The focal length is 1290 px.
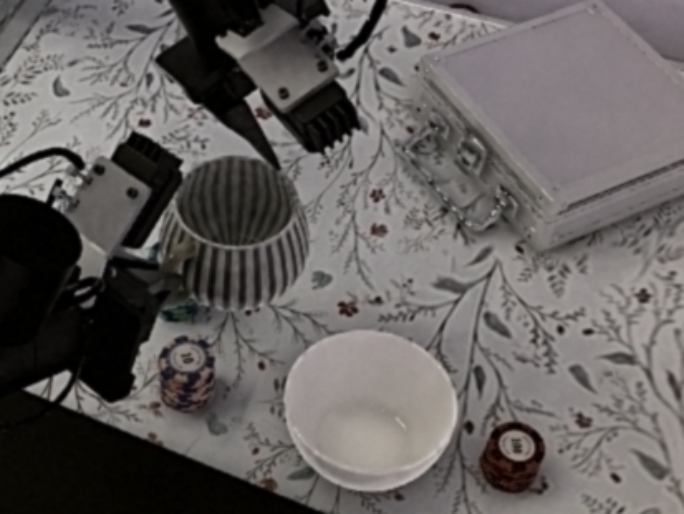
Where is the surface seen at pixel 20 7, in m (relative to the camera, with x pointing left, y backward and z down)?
(0.315, -1.244, -0.244)

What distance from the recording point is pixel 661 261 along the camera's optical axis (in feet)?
3.585

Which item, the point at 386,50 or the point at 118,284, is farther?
the point at 386,50

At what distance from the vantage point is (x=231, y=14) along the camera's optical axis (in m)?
0.720

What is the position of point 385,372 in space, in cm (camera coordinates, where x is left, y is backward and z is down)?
(-3.2, -96.0, 8.5)

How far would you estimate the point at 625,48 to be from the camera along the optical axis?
117.2 centimetres

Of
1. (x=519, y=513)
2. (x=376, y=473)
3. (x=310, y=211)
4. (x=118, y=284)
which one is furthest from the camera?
(x=310, y=211)

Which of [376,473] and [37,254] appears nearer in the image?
[37,254]

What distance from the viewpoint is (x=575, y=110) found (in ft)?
3.650

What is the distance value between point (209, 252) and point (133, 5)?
0.494 metres

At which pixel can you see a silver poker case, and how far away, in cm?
[572, 103], 111.8 cm

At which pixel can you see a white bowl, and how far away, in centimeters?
(370,430), 95.1 centimeters

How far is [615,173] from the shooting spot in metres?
1.065

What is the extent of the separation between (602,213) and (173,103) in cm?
39.4

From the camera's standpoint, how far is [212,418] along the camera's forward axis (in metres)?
0.952

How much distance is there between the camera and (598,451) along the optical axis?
0.963m

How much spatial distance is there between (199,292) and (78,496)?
0.171 metres

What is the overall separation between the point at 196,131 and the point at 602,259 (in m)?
0.371

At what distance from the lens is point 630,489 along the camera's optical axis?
94.4 cm
